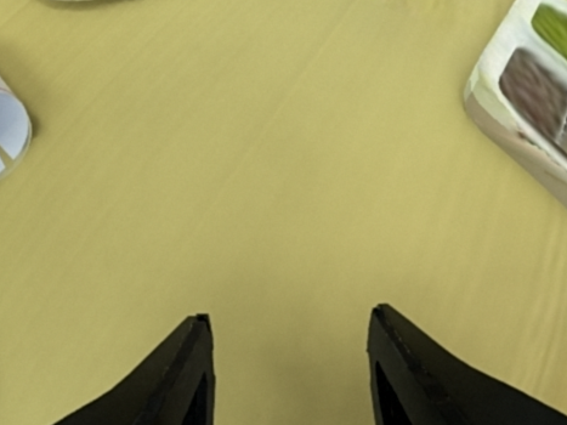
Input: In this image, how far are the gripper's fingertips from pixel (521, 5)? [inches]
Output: Approximately 11.1 inches.
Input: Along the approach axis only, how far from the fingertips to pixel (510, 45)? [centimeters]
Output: 16.9 centimeters from the fingertips.
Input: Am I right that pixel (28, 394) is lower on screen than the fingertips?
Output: Yes.
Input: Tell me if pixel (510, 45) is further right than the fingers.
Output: Yes
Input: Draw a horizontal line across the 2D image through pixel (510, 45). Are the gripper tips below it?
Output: Yes.
